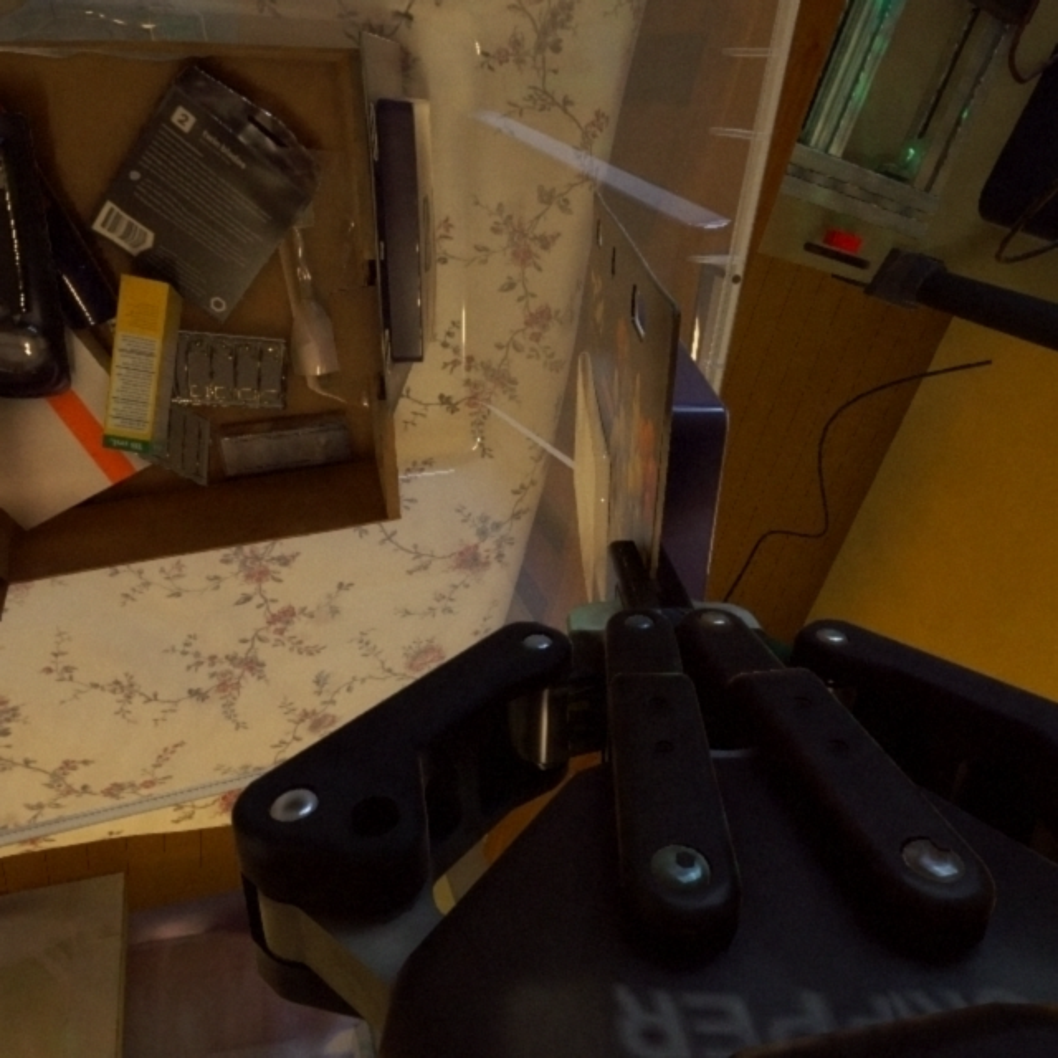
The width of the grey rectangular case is 35 millimeters.
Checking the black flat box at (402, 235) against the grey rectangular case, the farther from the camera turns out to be the grey rectangular case.
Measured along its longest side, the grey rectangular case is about 93 millimeters.
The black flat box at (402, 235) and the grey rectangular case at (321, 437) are 185 millimeters apart.
